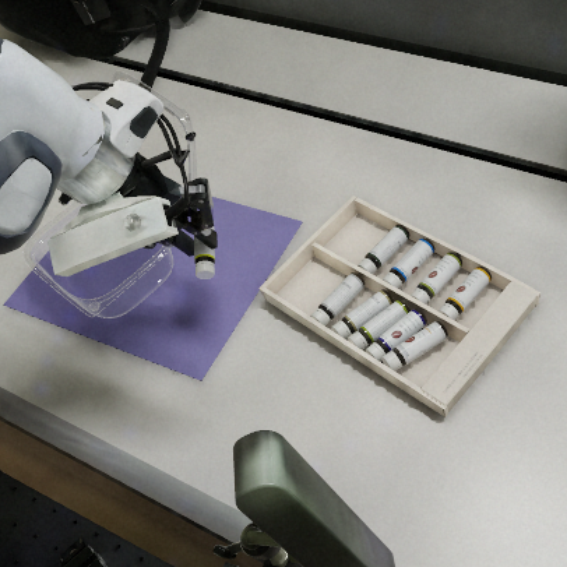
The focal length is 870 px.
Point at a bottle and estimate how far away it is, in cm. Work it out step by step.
Pixel: (376, 324)
Edge pixels: (364, 336), (404, 302)
Apparent size = √((404 − 364)² + (336 − 302)²) = 52 px
True size ≈ 6.2 cm
Depth = focal length × true size ÷ apparent size = 870 × 6.2 ÷ 52 = 103.7 cm
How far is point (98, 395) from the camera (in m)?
1.036
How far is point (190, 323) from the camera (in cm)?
107.4
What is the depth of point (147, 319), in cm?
109.1
